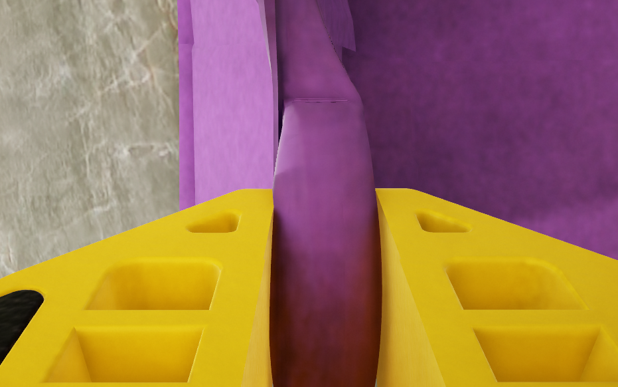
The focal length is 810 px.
Question: How far off is the spot at pixel 291,162 from whoever took this picture?
Answer: roughly 9.3 cm

Question: Which of the spot at pixel 317,129 and the spot at pixel 595,15 is at the greater distance from the camera?
Answer: the spot at pixel 595,15

Question: How far away does the spot at pixel 99,321 sit from the point where this was shot?
Answer: roughly 6.9 cm

Question: Report the depth value at the spot at pixel 371,352.
Answer: roughly 9.1 cm

